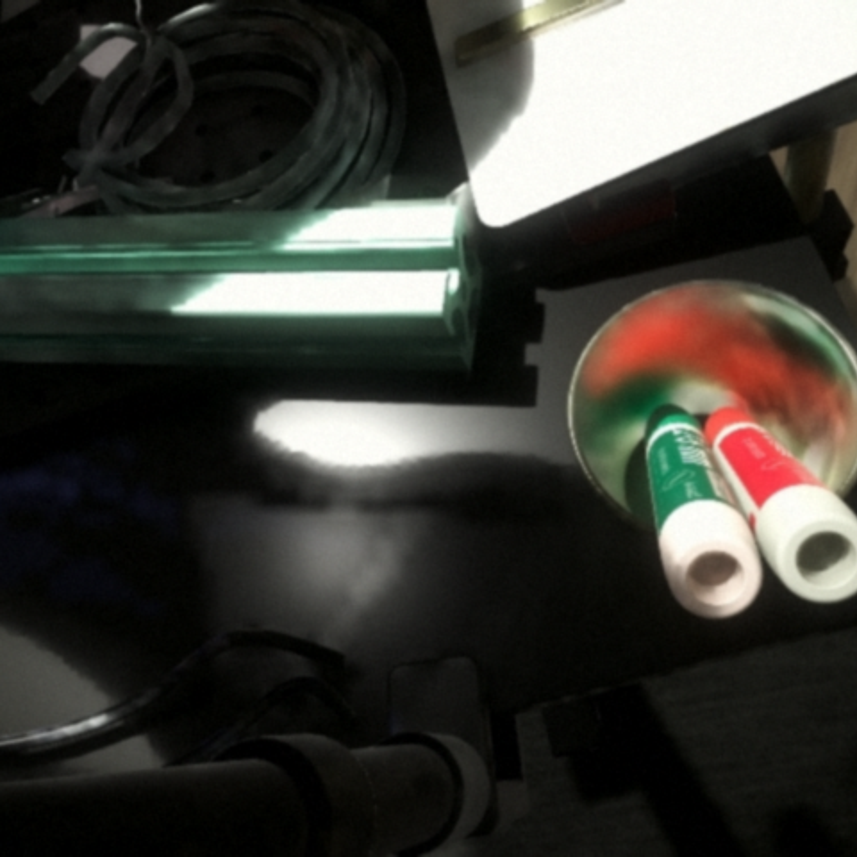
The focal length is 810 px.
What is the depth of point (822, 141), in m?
0.278
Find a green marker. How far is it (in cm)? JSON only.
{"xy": [682, 466], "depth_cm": 17.5}
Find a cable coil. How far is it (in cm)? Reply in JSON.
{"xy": [108, 108], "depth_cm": 33.6}
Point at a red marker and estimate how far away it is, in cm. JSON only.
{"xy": [782, 499], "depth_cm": 14.2}
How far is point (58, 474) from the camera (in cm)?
30.0
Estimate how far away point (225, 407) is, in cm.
29.6
